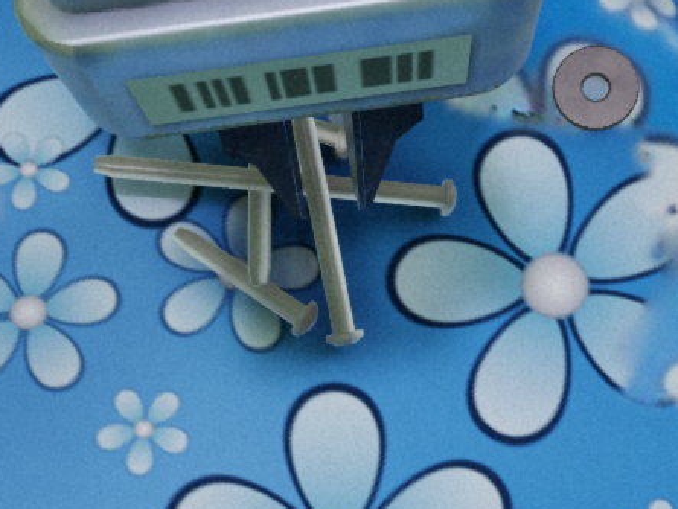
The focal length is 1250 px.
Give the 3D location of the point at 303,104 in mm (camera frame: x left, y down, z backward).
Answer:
(3, -13, -110)

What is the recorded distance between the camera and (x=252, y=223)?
0.26 meters

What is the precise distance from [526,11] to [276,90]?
0.02 meters

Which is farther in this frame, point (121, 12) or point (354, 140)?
point (354, 140)

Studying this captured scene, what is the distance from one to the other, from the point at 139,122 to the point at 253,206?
154mm

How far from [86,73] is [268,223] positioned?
16.6 cm

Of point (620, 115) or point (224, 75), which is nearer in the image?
point (224, 75)

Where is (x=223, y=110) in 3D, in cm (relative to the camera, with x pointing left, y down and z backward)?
(1.0, -1.3, -10.9)

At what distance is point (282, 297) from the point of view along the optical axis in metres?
0.26

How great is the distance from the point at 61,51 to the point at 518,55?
0.04m

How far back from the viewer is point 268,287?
0.858 ft

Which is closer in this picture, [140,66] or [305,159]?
[140,66]

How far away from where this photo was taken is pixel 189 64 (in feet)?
0.32

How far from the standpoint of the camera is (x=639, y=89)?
26.9cm

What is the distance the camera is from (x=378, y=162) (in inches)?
9.07

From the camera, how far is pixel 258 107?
0.11 m

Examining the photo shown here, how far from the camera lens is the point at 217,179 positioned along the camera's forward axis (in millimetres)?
261
